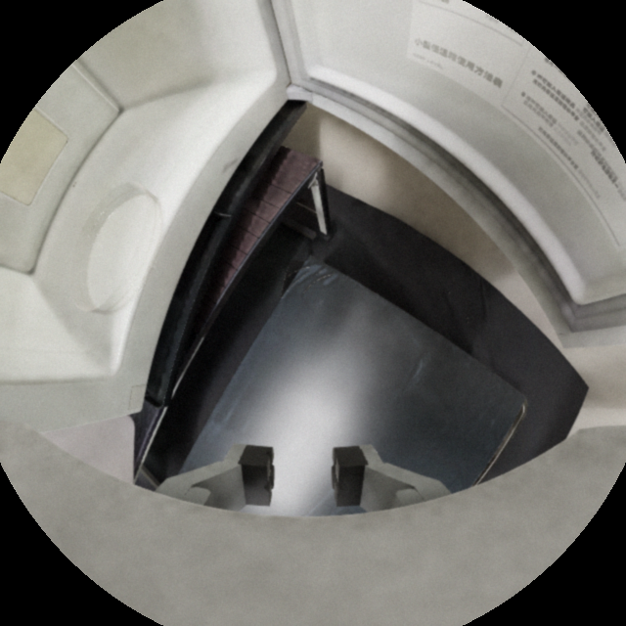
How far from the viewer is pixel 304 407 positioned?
18.0 cm

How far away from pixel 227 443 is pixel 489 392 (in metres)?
0.237

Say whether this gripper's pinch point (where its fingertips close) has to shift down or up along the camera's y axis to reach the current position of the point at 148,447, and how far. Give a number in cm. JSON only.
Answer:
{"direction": "down", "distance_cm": 9.4}

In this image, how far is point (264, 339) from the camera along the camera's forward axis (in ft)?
0.625

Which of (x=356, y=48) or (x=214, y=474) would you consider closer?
(x=214, y=474)

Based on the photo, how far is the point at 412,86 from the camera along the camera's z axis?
0.086 metres

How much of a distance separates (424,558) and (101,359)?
181 mm

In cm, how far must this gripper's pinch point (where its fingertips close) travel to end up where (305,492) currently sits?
13.4

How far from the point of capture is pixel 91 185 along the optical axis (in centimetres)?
14.8

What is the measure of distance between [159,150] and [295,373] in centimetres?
21.8

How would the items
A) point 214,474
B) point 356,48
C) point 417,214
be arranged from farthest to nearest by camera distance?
1. point 417,214
2. point 356,48
3. point 214,474

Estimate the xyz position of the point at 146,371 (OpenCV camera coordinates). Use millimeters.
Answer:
(-120, 42, 140)

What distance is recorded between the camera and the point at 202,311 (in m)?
0.194

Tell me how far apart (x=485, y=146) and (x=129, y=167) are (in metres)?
0.263

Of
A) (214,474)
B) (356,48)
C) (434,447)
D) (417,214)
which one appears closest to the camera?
(214,474)

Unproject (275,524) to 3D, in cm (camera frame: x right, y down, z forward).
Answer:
(-0.6, 3.6, 2.9)

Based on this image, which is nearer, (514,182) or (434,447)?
(514,182)

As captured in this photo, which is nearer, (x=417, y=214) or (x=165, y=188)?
(x=165, y=188)

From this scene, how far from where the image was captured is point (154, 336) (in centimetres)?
14.1

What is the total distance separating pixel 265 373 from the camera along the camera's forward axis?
0.187m

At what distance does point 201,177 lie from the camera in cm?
13.0

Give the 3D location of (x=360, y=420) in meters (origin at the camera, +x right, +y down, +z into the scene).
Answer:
(0.037, 0.084, 0.173)

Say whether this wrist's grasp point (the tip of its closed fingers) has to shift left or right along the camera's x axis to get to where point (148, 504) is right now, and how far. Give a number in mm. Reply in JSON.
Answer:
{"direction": "left", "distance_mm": 26}

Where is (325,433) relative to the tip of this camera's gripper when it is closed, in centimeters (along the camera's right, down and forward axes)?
(1.4, 4.0, 9.5)

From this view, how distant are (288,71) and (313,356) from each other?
10.45 inches

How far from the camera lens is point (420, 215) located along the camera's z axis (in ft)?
1.006

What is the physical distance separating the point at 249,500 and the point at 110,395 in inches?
4.68
